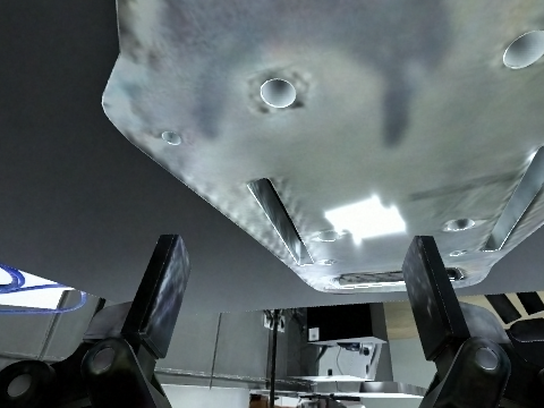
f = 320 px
How far does the camera sit from the point at (541, 393)? Give it in inches. A rough figure will do. Return JSON.
Answer: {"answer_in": 3}
the point at (130, 27) vs the point at (280, 146), which is further away
Return JSON.
Answer: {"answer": "point at (280, 146)"}
how much further is the point at (212, 290) than the point at (445, 237) from the cam
Give it in inches. A rough figure will do. Return JSON.
Answer: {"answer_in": 7}
